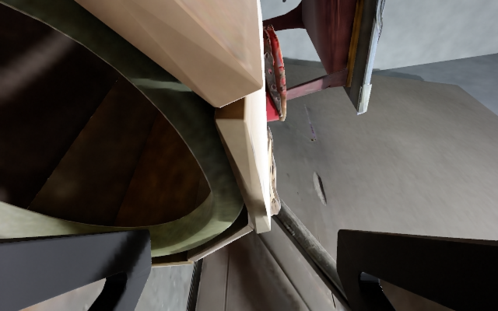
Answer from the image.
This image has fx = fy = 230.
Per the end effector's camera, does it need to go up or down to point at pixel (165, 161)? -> Up
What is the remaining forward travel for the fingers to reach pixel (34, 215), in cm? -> ~5.0 cm
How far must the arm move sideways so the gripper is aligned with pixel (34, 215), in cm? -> Left by 11.6 cm
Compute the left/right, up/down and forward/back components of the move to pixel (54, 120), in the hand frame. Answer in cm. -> Left by 14.6 cm, then up by 4.7 cm, then forward by 10.3 cm
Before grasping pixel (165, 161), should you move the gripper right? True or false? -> False
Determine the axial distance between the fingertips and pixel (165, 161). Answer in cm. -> ~10.7 cm
